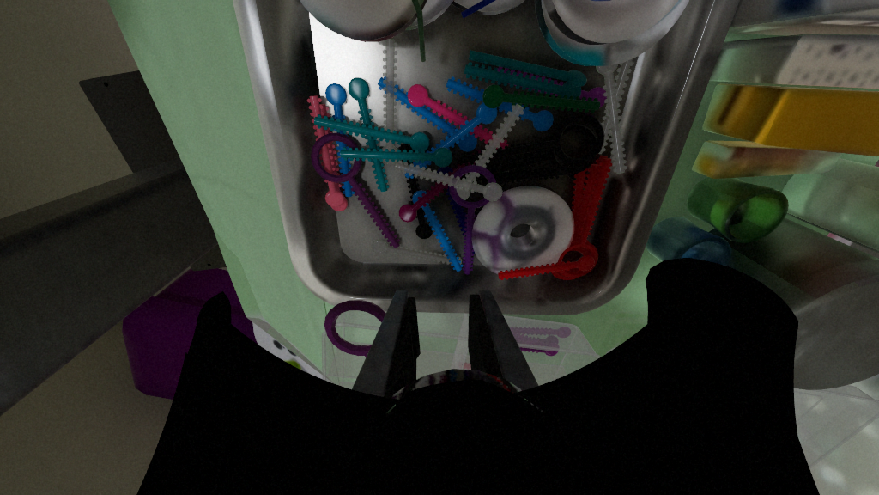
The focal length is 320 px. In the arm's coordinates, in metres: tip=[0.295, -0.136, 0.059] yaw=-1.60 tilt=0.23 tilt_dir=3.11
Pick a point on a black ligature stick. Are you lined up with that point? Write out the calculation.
Black ligature stick: at (518, 164)
Spot straight below the gripper: (441, 198)
Gap right in the picture ≈ 0.043 m
Gap up in the picture ≈ 0.023 m
Picture right, in the arm's axes = (cos(yaw), sin(yaw)) = (cos(-1.60), sin(-1.60)) = (-0.029, -1.000)
Picture up, in the arm's axes = (-sin(yaw), cos(yaw)) = (1.000, -0.029)
Move = gap right × picture right + gap up × picture up = 0.043 × (-0.029, -1.000) + 0.023 × (1.000, -0.029) = (0.022, -0.044) m
Goal = tip + move = (0.295, -0.136) + (0.022, -0.044) = (0.317, -0.180) m
Distance to move = √(0.022² + (-0.044)²) = 0.049 m
Lined up (within 0.02 m)? 0.049 ≥ 0.02, so no
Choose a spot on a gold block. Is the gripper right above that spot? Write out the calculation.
Gold block: at (789, 119)
Spot straight below the gripper: (441, 198)
Gap right in the picture ≈ 0.153 m
Gap up in the picture ≈ 0.050 m
Picture right, in the arm's axes = (cos(yaw), sin(yaw)) = (cos(-1.60), sin(-1.60)) = (-0.029, -1.000)
Picture up, in the arm's axes = (-sin(yaw), cos(yaw)) = (1.000, -0.029)
Move = gap right × picture right + gap up × picture up = 0.153 × (-0.029, -1.000) + 0.050 × (1.000, -0.029) = (0.046, -0.154) m
Goal = tip + move = (0.295, -0.136) + (0.046, -0.154) = (0.341, -0.290) m
Distance to move = √(0.046² + (-0.154)²) = 0.161 m
Lined up (within 0.02 m)? 0.161 ≥ 0.02, so no
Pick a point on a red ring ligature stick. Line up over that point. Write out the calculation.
Red ring ligature stick: at (597, 188)
Spot straight below the gripper: (441, 198)
Gap right in the picture ≈ 0.089 m
Gap up in the picture ≈ 0.011 m
Picture right, in the arm's axes = (cos(yaw), sin(yaw)) = (cos(-1.60), sin(-1.60)) = (-0.029, -1.000)
Picture up, in the arm's axes = (-sin(yaw), cos(yaw)) = (1.000, -0.029)
Move = gap right × picture right + gap up × picture up = 0.089 × (-0.029, -1.000) + 0.011 × (1.000, -0.029) = (0.008, -0.089) m
Goal = tip + move = (0.295, -0.136) + (0.008, -0.089) = (0.303, -0.225) m
Distance to move = √(0.008² + (-0.089)²) = 0.089 m
Lined up to begin with (within 0.02 m)? 0.089 ≥ 0.02, so no
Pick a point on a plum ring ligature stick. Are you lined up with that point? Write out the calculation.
Plum ring ligature stick: at (315, 151)
Spot straight below the gripper: (441, 198)
Gap right in the picture ≈ -0.069 m
Gap up in the picture ≈ 0.031 m
Picture right, in the arm's axes = (cos(yaw), sin(yaw)) = (cos(-1.60), sin(-1.60)) = (-0.029, -1.000)
Picture up, in the arm's axes = (-sin(yaw), cos(yaw)) = (1.000, -0.029)
Move = gap right × picture right + gap up × picture up = -0.069 × (-0.029, -1.000) + 0.031 × (1.000, -0.029) = (0.033, 0.068) m
Goal = tip + move = (0.295, -0.136) + (0.033, 0.068) = (0.328, -0.068) m
Distance to move = √(0.033² + 0.068²) = 0.076 m
Lined up (within 0.02 m)? 0.076 ≥ 0.02, so no
